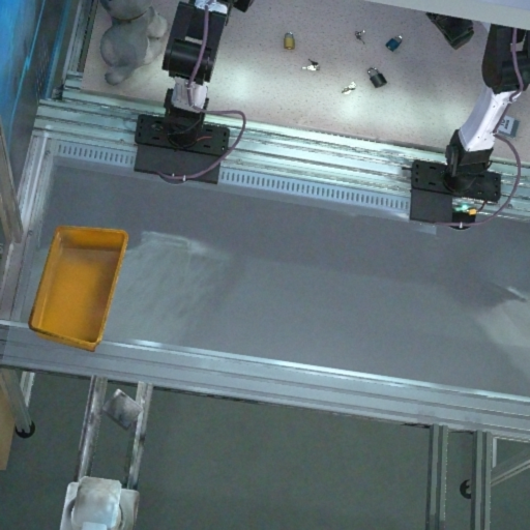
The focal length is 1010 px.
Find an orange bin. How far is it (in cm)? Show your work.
Pixel: (66, 283)
Edges: (61, 343), (92, 227)
Apparent span = √((92 - 61)² + (343 - 227)²) = 120 px
Physical span ≈ 23.7 cm
Distance from the camera = focal length × physical span / apparent span = 1010 × 23.7 / 120 = 199.5 cm
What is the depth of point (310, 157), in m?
2.229
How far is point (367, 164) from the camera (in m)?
2.243
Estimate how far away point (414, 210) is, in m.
2.198
